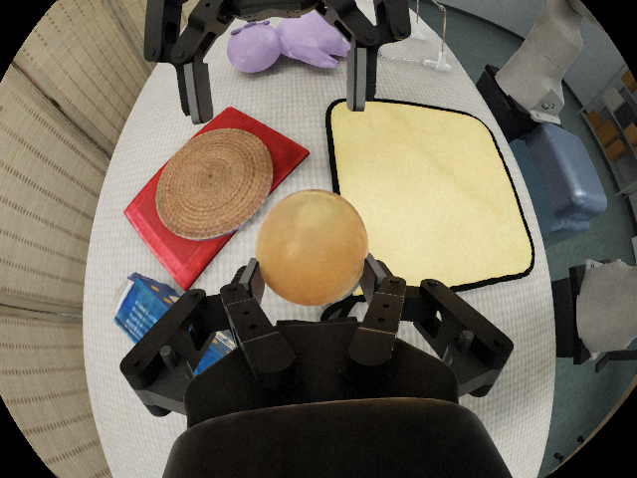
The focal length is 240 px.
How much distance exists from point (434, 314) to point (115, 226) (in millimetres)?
379

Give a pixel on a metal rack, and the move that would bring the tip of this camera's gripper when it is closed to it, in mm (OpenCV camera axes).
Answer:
(441,66), offset (253, -369, 207)

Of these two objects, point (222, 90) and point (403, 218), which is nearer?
point (403, 218)

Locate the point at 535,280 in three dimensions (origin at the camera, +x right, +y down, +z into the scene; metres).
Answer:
(0.314, 0.060, 0.251)

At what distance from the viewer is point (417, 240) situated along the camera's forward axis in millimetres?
258

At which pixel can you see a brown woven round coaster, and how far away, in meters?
[225,169], 0.270 meters

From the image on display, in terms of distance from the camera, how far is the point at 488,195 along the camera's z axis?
280 mm

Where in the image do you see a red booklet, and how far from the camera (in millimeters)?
[184,272], 238 millimeters

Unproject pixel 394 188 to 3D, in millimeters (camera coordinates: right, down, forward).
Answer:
(90, -60, 276)

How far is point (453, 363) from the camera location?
68 mm

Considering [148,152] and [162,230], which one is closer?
[162,230]

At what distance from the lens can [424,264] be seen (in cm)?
25.0

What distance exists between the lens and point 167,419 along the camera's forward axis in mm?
192

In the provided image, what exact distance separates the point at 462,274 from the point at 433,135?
0.199 meters

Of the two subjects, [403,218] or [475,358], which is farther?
[403,218]

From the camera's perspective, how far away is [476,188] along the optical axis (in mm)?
281

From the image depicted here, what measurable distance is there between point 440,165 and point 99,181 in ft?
2.627

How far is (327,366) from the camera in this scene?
2.58 inches

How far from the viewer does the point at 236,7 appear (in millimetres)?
79

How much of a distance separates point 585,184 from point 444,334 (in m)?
0.560
